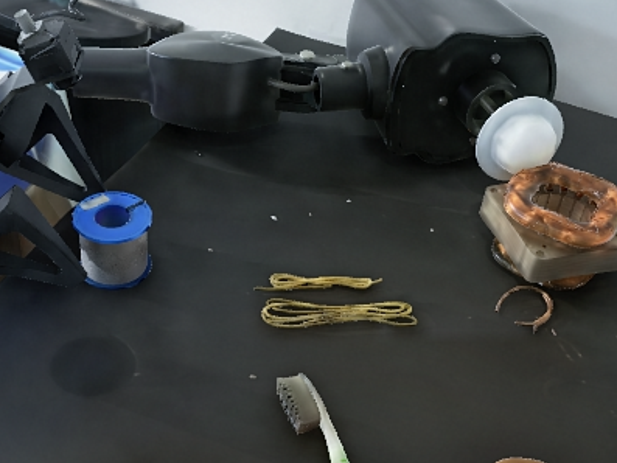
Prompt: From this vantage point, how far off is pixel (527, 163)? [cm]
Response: About 67.2 centimeters.

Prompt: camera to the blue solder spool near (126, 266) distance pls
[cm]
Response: About 61.7 centimeters.

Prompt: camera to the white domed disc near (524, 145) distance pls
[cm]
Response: About 66.3 centimeters.

